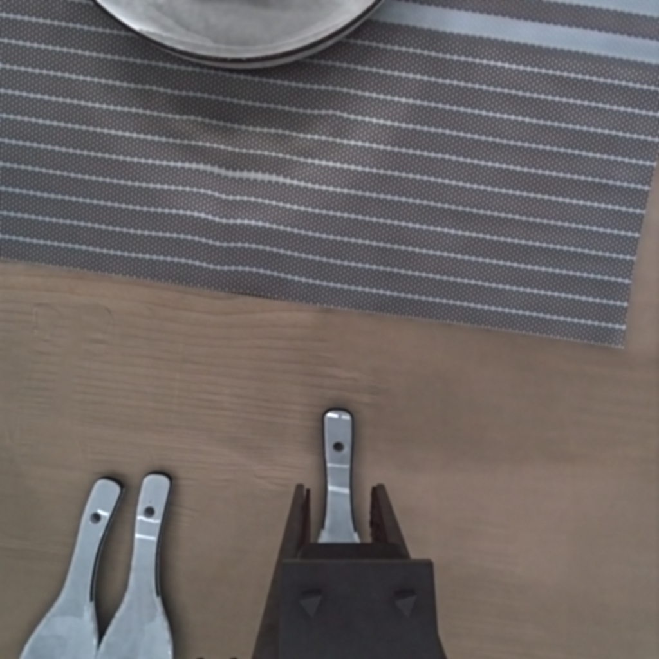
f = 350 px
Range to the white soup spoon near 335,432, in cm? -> The camera is separated from the white soup spoon near 335,432 by 19.3cm.
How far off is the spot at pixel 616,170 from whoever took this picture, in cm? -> Relative to the camera, the spot at pixel 616,170 sits at a depth of 19.1cm.
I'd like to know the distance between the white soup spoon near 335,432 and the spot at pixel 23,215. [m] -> Measured in 3D, the distance from the white soup spoon near 335,432 to the spot at pixel 23,215 is 0.207m.
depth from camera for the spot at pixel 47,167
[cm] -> From the lens, the spot at pixel 47,167 is about 19.1cm away.
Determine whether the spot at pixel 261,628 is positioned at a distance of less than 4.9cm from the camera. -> No
